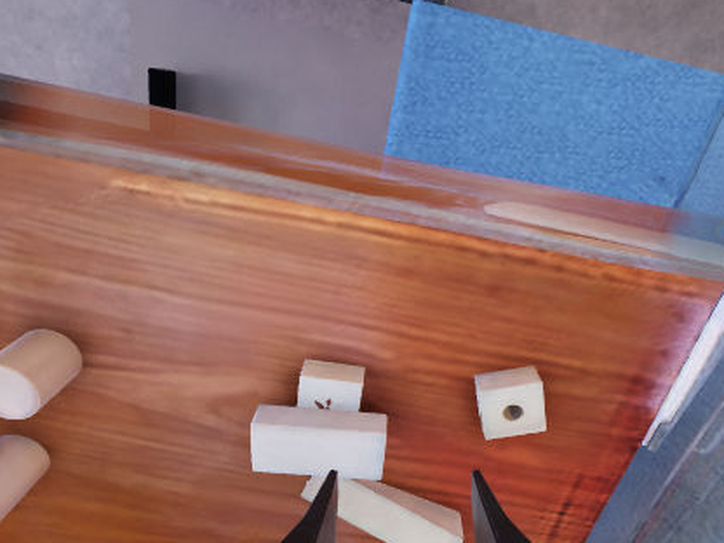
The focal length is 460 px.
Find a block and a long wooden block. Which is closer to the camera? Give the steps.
Block: at (340, 383), depth ≈ 21.7 cm
Long wooden block: at (427, 528), depth ≈ 25.9 cm
Compare the depths: 21.7 < 25.9
Closer: block
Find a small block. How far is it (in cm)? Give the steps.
Position in the image: (514, 401)
Opposite edges: (506, 369), (516, 435)
Span in pixels = √((516 − 506)² + (435 − 369)²) = 67 px
Real span ≈ 3.3 cm
Distance from the camera = focal length × real span ÷ span in pixels = 460 × 3.3 ÷ 67 = 22.7 cm
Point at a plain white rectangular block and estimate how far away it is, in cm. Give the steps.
Position in the image: (345, 444)
Opposite edges: (250, 437), (384, 447)
Span in pixels = √((384 − 250)² + (447 − 437)²) = 134 px
Real span ≈ 6.1 cm
Distance from the camera = focal length × real span ÷ span in pixels = 460 × 6.1 ÷ 134 = 20.9 cm
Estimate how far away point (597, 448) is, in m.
0.25
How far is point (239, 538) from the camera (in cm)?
28.3
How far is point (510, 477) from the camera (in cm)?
26.3
